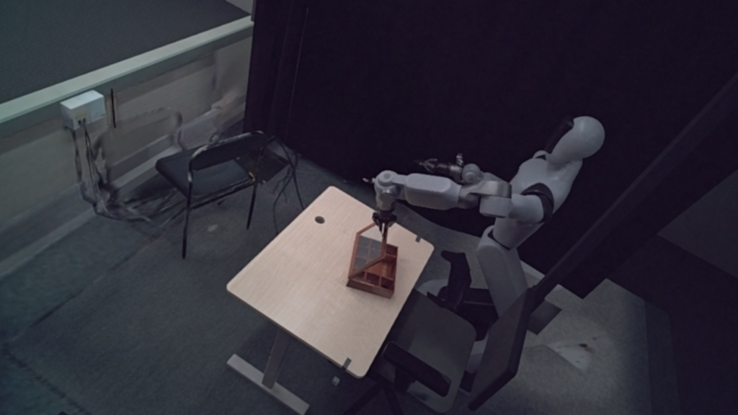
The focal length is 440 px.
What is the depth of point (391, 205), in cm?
154.4
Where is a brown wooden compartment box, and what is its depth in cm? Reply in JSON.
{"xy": [380, 279], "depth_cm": 179.7}
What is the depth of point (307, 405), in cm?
204.5
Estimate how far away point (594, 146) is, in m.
1.590
